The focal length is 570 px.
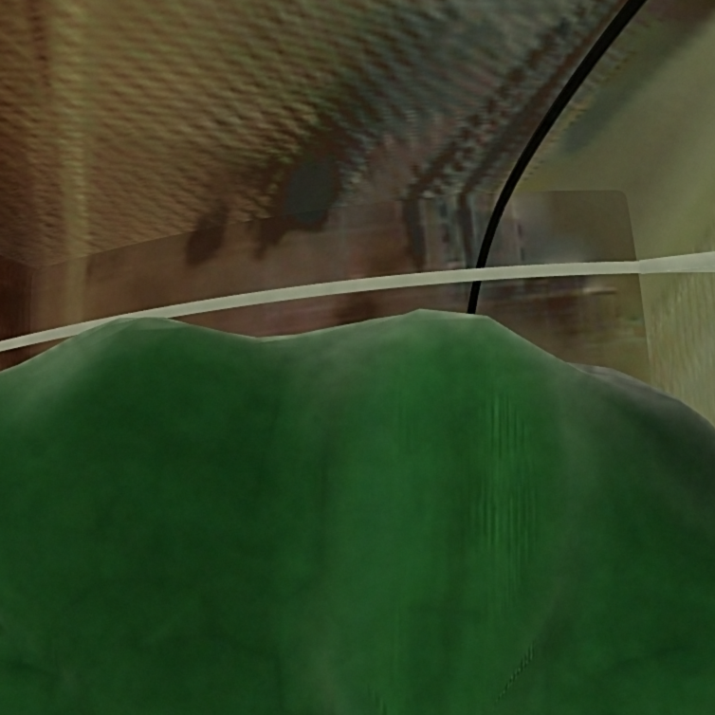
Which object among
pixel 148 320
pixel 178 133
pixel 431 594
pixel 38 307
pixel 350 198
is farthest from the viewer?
pixel 38 307

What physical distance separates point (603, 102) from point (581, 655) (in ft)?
1.154

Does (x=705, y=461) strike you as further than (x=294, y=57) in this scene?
No

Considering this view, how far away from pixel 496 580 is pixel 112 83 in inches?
12.79

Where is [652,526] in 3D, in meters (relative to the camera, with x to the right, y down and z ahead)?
(0.040, 0.022, 0.067)

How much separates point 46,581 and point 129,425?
0.107 feet

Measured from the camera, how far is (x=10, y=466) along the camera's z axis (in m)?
0.091

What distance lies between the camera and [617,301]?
44.7 cm

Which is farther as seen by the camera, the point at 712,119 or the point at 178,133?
the point at 178,133

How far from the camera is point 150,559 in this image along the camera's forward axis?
81mm

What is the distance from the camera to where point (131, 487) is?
0.273 feet

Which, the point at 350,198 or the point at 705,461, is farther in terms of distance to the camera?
the point at 350,198

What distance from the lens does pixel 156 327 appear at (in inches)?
4.22

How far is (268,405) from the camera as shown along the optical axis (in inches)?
3.50

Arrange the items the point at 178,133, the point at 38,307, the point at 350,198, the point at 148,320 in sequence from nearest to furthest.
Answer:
the point at 148,320, the point at 178,133, the point at 350,198, the point at 38,307

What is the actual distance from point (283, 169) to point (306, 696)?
15.54 inches

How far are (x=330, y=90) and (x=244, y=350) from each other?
0.261 meters

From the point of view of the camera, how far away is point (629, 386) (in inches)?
3.93

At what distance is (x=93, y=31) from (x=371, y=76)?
153mm

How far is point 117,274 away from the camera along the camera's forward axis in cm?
52.5

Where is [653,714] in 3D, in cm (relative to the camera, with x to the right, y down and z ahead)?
(4.0, 5.0, 6.1)

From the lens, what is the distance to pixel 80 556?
86 mm

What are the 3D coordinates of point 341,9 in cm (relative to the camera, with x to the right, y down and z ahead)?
(-1.4, -16.7, 24.2)
